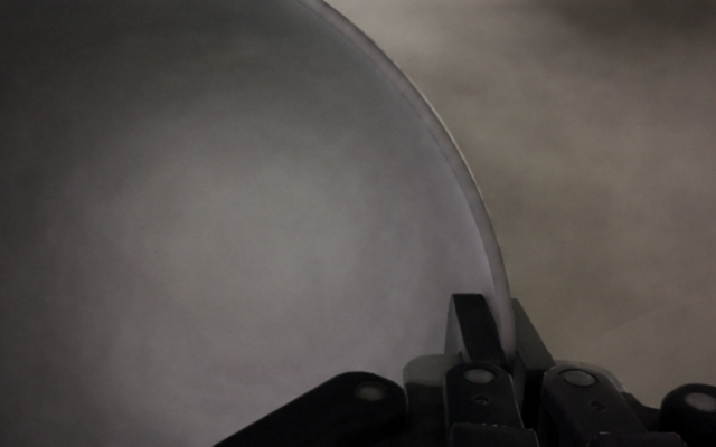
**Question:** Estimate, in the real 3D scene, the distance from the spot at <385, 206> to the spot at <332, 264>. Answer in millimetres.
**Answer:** 25 mm

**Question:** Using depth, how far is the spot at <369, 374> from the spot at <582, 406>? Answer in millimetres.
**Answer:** 34 mm

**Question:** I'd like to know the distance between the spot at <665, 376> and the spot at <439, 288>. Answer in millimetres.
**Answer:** 110 mm

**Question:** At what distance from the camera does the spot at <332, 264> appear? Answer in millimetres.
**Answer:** 213 mm

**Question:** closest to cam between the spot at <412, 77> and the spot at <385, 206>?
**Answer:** The spot at <385, 206>

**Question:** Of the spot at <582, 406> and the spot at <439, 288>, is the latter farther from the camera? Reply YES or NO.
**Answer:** YES

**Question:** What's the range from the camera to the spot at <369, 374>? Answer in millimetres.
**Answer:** 124 mm

